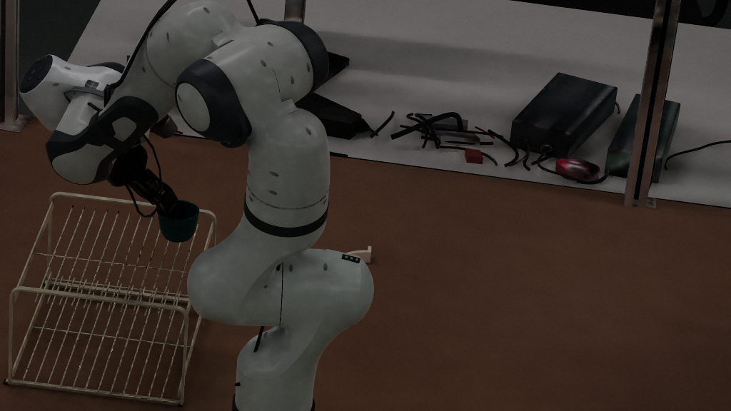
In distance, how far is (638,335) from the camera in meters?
4.010

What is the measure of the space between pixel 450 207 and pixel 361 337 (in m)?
0.454

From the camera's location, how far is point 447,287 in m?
4.085

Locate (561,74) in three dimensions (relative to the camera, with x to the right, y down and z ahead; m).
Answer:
(0.372, -0.249, 4.669)

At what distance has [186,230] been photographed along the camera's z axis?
12.315ft

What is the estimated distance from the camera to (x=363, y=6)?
498.3 centimetres

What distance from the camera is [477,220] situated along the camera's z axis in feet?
14.051

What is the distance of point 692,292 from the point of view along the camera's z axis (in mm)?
4138

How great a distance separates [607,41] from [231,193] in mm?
1019

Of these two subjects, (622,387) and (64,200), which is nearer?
(622,387)

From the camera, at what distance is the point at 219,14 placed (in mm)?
3254

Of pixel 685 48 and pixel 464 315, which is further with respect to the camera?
pixel 685 48

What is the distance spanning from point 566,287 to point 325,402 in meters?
0.553

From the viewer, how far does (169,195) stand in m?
3.706

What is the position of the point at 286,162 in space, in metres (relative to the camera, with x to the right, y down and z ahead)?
(-0.102, -0.056, 3.189)

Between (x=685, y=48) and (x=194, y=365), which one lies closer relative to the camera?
(x=194, y=365)

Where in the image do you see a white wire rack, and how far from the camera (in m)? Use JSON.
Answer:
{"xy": [47, 386], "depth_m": 3.712}

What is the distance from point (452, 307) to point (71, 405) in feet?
2.254
